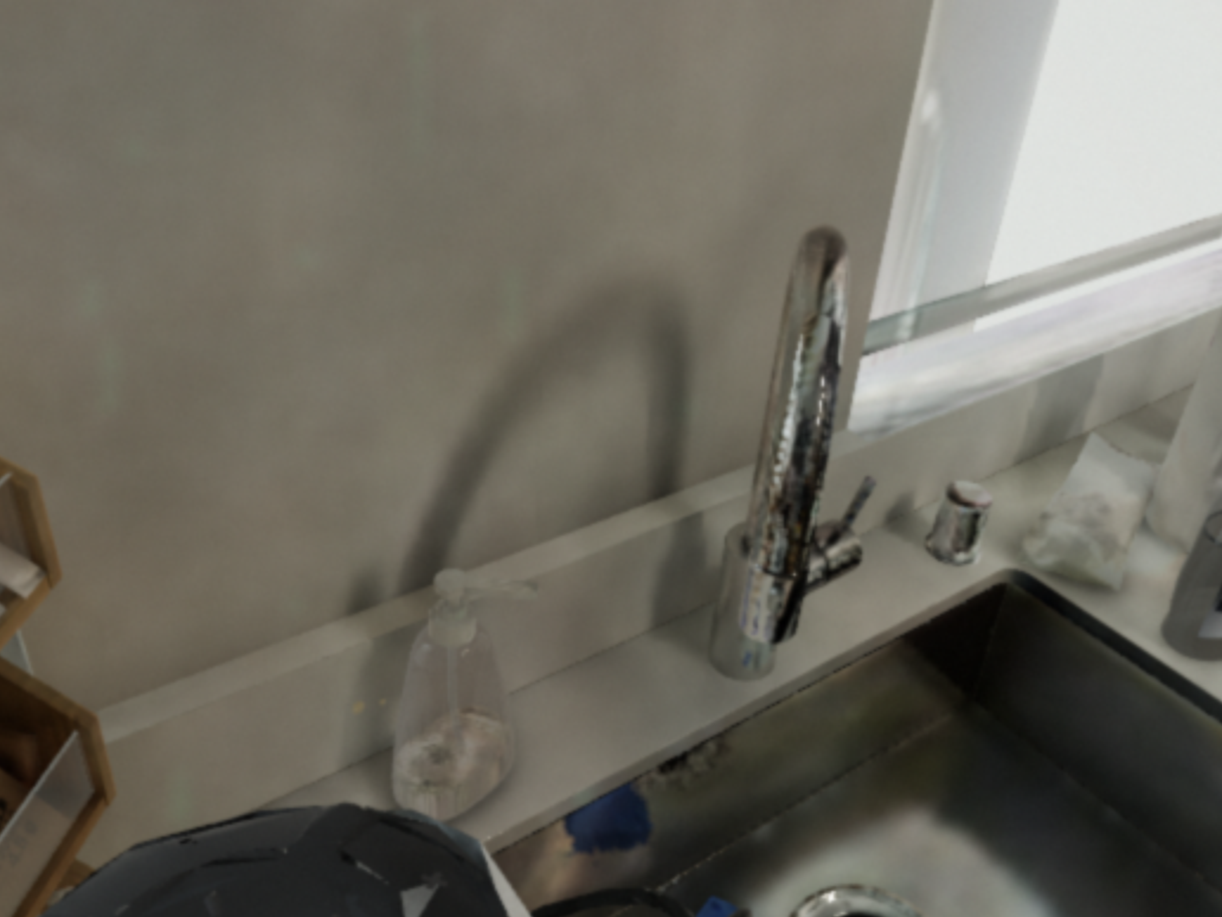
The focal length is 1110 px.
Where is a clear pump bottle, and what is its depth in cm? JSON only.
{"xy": [448, 742], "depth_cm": 66.6}
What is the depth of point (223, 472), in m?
0.602
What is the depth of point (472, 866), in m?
0.153
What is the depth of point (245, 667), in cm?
66.1
